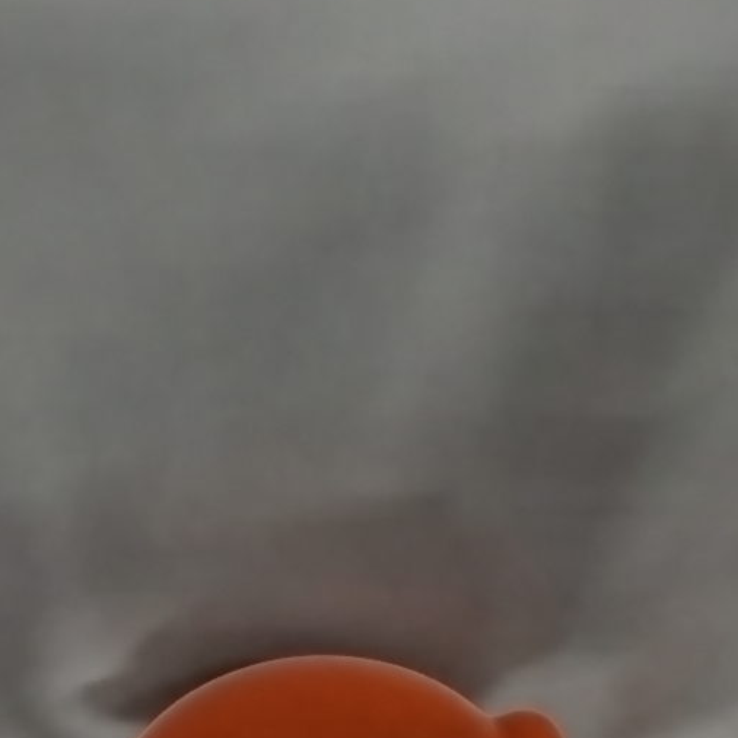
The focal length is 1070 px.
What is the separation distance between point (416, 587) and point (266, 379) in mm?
38

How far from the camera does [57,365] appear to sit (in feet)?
0.349

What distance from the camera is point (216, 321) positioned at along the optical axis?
0.103 meters

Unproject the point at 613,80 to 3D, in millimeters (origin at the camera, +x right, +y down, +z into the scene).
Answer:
(20, -23, 88)

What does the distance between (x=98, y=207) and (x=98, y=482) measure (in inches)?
1.42

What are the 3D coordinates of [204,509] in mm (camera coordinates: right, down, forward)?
(-19, 16, 121)

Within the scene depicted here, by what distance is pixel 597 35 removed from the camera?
8.5 cm

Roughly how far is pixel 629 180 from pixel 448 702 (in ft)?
0.210

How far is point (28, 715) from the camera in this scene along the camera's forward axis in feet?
0.488

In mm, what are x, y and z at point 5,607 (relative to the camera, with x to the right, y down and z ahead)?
(-46, 30, 132)

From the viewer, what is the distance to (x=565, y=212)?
0.315 ft

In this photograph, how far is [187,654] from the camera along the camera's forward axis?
140 millimetres

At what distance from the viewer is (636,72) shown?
0.287ft

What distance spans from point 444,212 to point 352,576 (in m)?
0.053

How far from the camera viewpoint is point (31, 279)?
99 millimetres

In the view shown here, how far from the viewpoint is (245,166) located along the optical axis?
0.092 m
